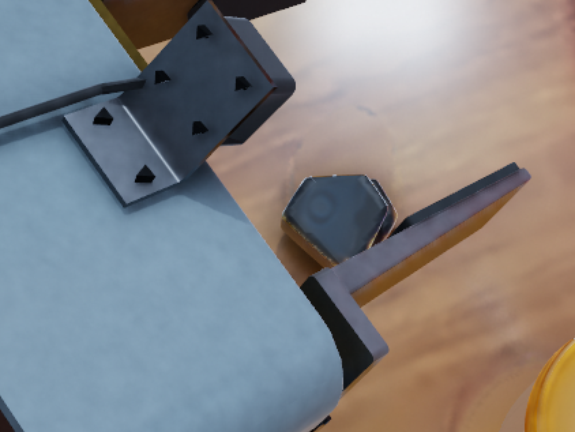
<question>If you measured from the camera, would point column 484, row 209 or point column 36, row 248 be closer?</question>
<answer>Point column 36, row 248</answer>
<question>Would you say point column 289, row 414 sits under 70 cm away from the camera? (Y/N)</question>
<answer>Y</answer>
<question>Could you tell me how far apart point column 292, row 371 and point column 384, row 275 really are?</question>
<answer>5.4 cm</answer>
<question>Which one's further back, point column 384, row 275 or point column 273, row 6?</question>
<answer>Point column 273, row 6</answer>
